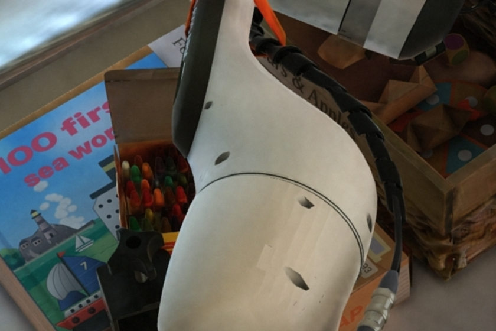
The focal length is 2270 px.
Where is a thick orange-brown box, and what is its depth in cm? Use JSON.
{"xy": [22, 299], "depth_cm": 174.4}
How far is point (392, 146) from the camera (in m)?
1.68
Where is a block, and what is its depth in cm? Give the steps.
Pixel: (421, 86)
Endpoints: (389, 80), (408, 109)
Span in the image = √((408 − 389)² + (109 − 80)²) = 35 px
True span ≈ 2.8 cm
Depth = focal length × true span / span in the image = 2270 × 2.8 / 35 = 181.6 cm
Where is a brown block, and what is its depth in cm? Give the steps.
Pixel: (434, 124)
Endpoints: (428, 110), (445, 141)
Span in the image = √((445 − 428)² + (141 − 110)²) = 35 px
True span ≈ 2.8 cm
Depth = focal length × true span / span in the image = 2270 × 2.8 / 35 = 181.6 cm
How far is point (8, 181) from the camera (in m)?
1.77
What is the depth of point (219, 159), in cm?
137.0
